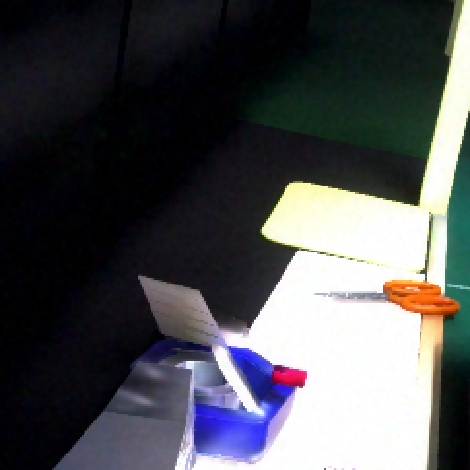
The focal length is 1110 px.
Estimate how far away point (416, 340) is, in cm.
109.7
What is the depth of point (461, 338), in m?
1.14
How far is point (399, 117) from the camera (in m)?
2.14
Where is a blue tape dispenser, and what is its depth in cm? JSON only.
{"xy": [249, 422], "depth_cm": 80.9}
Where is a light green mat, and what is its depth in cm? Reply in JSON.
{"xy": [352, 212], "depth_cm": 146.5}
